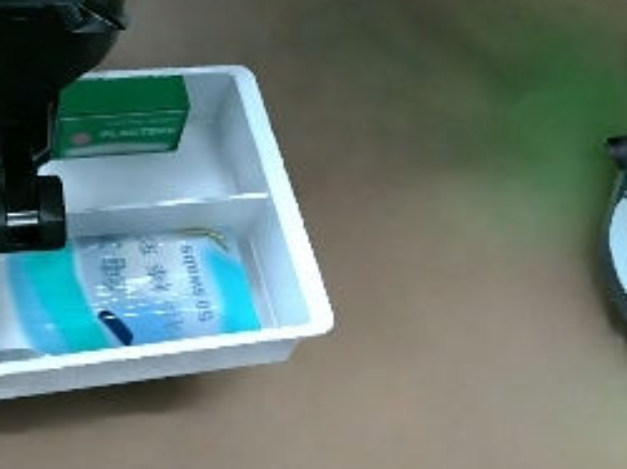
What's the depth to the spot at (156, 51)? Reply in plain English. -> Somewhere near 62.6 cm.
By what amount is the spot at (615, 81) deeper than the spot at (129, 412)? Reply in plain English. -> Around 23.6 cm, I think.
Judging from the image, how far is the spot at (104, 169) from the spot at (156, 51)? Reply in plain English. -> Straight line: 18.2 cm.
From where this photo was taken, how far away is the spot at (600, 151)? Reply in plain English. -> Roughly 68.2 cm.
Tell me how far into the scene the spot at (161, 94) sits, measured from the camera. Reply in plain English. -> The camera is 45.1 cm from the spot at (161, 94).
Work out how far the spot at (417, 397) is from the camera's viewpoint. Reply in plain English. -> 54.1 cm, roughly.
